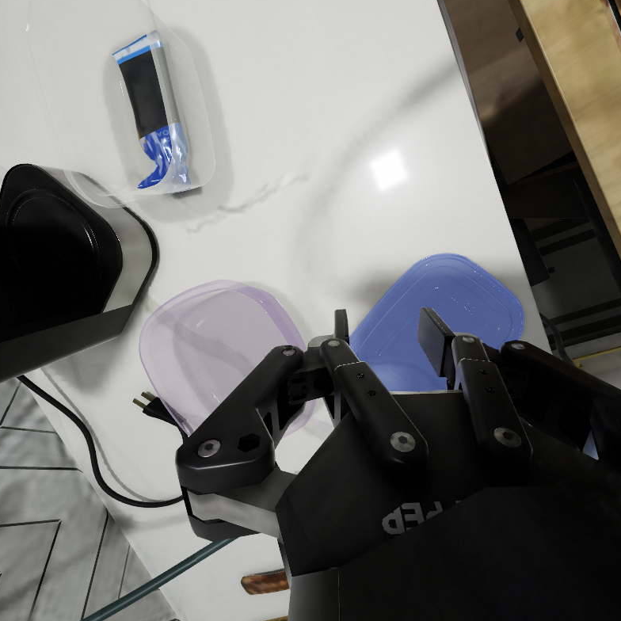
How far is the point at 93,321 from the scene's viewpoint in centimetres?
32.3

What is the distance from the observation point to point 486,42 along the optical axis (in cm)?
83.1

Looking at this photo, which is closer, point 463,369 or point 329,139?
point 463,369

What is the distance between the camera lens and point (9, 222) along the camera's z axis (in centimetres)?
32.4

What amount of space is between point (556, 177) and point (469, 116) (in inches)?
16.16

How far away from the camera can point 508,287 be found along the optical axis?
0.763ft

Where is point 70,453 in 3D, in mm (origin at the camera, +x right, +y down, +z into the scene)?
(-341, 205, 488)

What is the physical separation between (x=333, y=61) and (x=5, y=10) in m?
0.332

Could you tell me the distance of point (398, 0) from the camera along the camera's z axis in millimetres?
201

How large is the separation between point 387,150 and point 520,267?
14.9 cm

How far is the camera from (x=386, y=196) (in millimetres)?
244

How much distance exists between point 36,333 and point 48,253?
9.2cm

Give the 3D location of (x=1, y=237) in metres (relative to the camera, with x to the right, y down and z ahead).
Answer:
(-0.304, -0.077, 0.334)

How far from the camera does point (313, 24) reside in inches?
8.84

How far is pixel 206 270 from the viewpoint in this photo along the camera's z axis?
0.323m

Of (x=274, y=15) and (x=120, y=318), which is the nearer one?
(x=274, y=15)

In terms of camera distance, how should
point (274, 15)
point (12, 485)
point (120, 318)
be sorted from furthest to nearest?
point (12, 485) > point (120, 318) > point (274, 15)
